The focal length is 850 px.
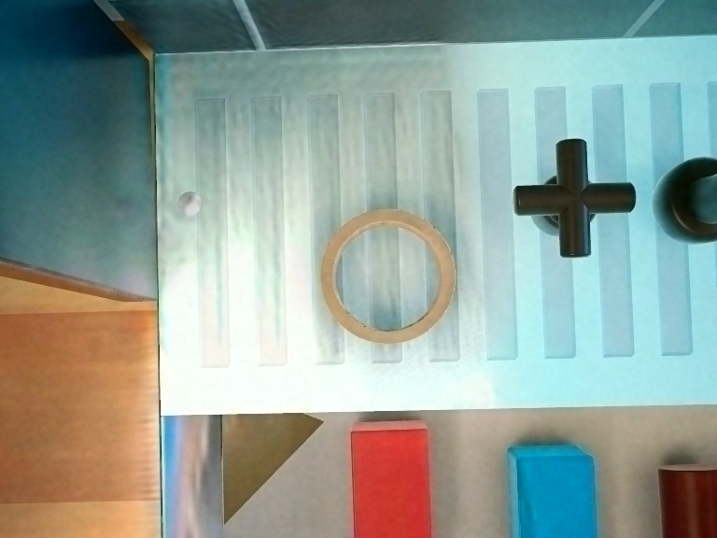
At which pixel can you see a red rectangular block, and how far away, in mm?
[392, 460], 327 mm

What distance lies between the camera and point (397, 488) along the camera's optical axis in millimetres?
327

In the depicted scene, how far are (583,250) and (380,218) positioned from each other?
60mm

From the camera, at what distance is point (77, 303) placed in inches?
10.65

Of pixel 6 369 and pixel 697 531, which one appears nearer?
pixel 6 369

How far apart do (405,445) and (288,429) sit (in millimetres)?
56

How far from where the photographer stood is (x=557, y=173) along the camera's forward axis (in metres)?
0.246

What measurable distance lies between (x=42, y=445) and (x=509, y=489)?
184mm

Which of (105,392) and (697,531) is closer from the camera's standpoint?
(105,392)

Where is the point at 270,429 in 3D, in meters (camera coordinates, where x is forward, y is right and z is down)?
(0.358, -0.037, 0.068)

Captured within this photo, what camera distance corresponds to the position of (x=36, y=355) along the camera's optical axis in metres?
0.270

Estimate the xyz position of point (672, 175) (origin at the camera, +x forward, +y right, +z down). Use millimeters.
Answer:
(255, 95, -28)

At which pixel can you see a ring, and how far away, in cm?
[430,317], 25.2 cm

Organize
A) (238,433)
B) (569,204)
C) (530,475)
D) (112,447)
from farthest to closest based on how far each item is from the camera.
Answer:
(238,433)
(530,475)
(112,447)
(569,204)

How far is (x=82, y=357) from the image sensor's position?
0.270 metres

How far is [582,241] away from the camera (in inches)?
9.48

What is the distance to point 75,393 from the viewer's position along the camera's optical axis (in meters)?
0.269

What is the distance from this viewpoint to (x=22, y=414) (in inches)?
10.60

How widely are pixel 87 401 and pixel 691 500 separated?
227 millimetres
